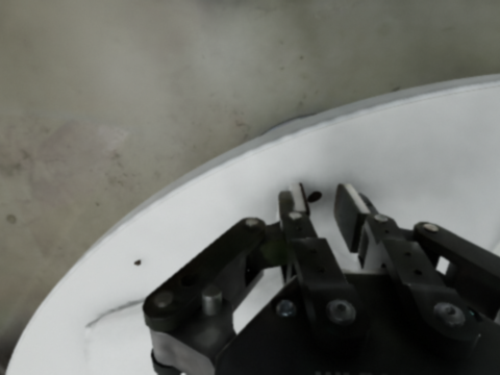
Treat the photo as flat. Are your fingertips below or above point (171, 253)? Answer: Above
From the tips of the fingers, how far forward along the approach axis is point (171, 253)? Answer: Around 0.6 cm
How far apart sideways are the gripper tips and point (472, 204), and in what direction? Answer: 9.5 cm right
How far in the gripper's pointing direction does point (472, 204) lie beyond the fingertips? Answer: Around 0.7 cm
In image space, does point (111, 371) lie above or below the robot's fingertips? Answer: Below
